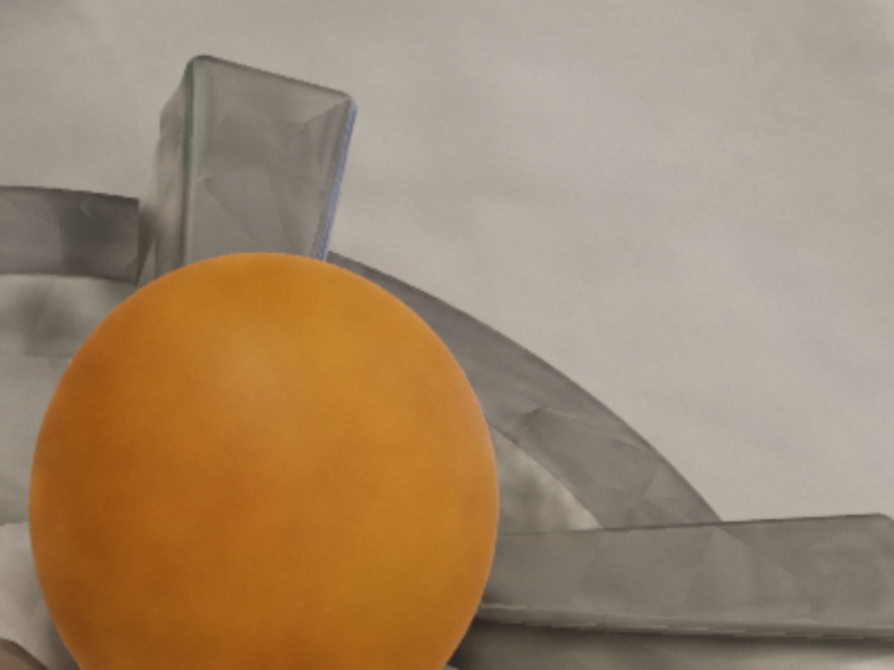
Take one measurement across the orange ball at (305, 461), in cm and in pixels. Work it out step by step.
Real size ≈ 4.1 cm
Endpoints: (33, 461), (494, 461)
Apparent size = 494 - 33 = 461 px
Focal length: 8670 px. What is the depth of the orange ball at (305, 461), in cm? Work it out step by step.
Depth = focal length × real size / apparent size = 8670 × 4.1 / 461 = 77.1 cm
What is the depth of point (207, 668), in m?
0.77
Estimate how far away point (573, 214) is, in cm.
88.4
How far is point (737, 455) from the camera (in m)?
0.86
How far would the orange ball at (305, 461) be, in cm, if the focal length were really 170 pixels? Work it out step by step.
Depth = focal length × real size / apparent size = 170 × 4.1 / 461 = 1.5 cm
